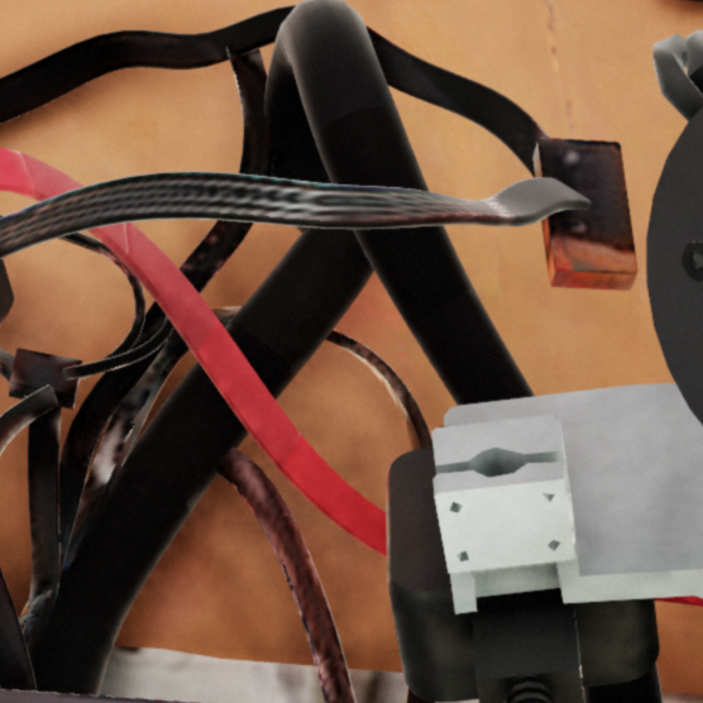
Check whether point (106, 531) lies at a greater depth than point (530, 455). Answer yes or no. yes
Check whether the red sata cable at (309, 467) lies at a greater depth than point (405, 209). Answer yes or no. yes
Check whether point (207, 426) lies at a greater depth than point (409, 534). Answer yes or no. yes
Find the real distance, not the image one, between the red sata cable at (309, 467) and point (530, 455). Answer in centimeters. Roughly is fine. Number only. 14
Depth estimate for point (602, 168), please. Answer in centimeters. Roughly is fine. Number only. 54
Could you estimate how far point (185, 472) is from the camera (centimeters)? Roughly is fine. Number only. 61
